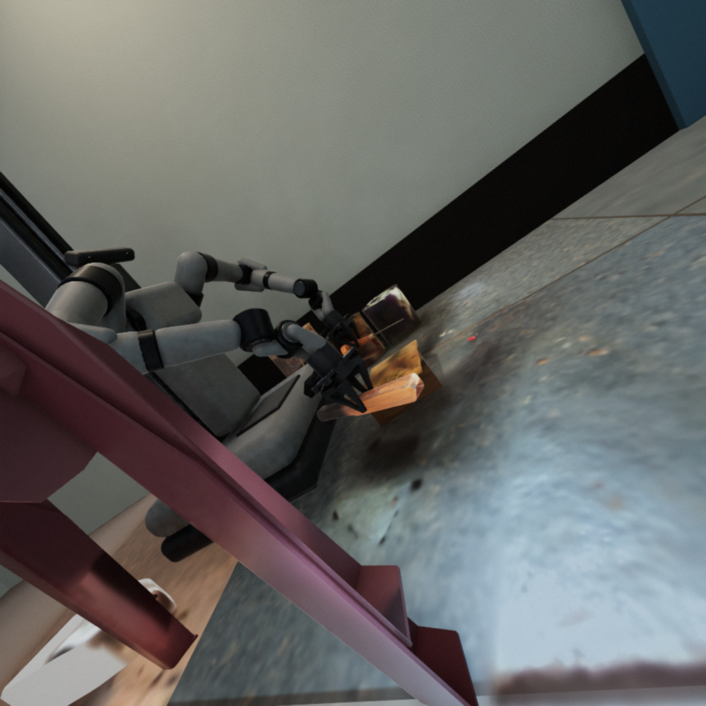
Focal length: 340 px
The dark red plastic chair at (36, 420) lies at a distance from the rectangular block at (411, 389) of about 0.450 meters.
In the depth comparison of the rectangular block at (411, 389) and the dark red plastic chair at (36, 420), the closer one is the dark red plastic chair.
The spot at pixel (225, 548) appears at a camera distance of 0.270 meters.
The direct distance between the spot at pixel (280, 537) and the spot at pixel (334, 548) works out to 0.156 meters.
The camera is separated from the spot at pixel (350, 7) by 1.254 meters.
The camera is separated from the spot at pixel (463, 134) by 1.349 meters.
